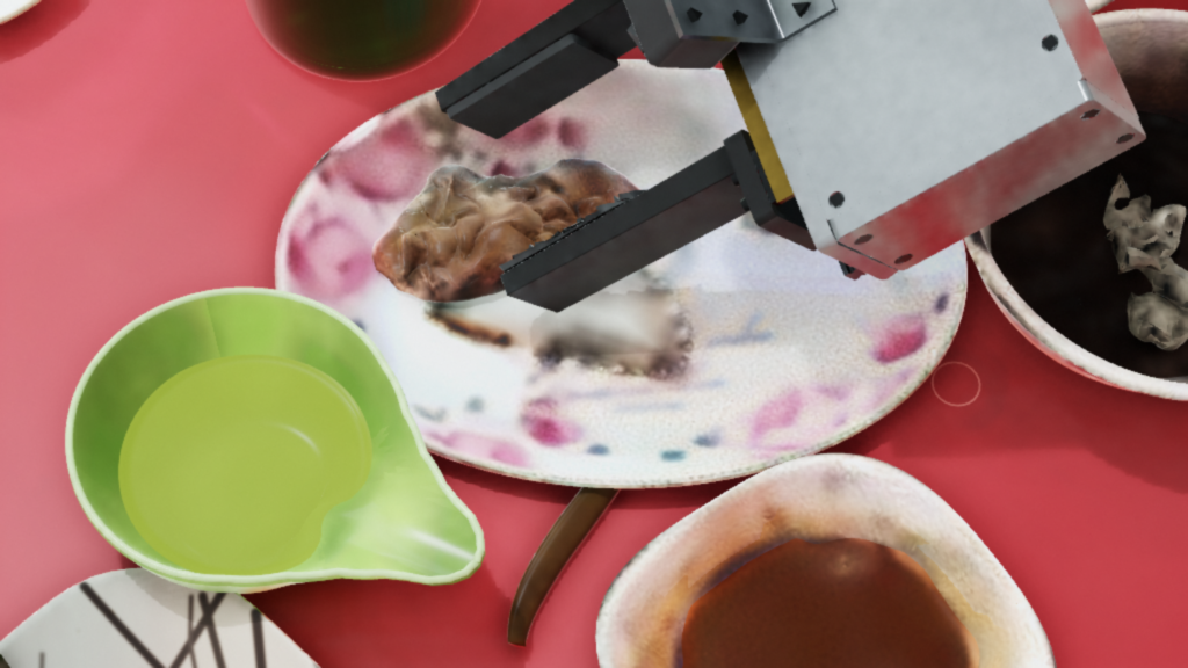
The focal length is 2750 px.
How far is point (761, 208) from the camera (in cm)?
73.3
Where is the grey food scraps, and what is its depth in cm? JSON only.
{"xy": [1156, 318], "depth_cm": 79.2}
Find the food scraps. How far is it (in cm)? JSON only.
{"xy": [1137, 226], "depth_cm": 81.1}
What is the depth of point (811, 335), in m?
0.805
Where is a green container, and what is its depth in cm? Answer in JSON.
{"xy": [176, 406], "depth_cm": 76.6}
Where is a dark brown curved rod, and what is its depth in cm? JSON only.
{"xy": [524, 597], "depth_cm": 75.8}
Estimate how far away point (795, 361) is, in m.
0.801
